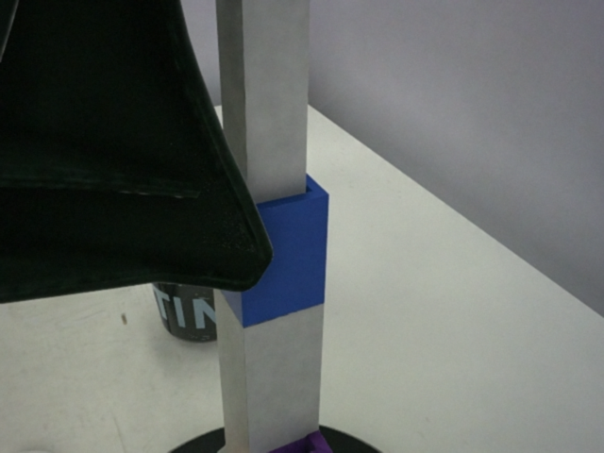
Relative to the camera, is the point at [360, 122] farther off than the point at [214, 248]?
yes

Relative to the camera, is the point at [411, 354] farther off than the point at [228, 302]?
yes

Relative to the camera, is the point at [64, 173] farther off than the point at [197, 220]?
no

the camera and the point at [235, 188] less than 0.07 m apart?
no

The point at [64, 173] and the point at [228, 302]: distance (metres)?
0.098 m

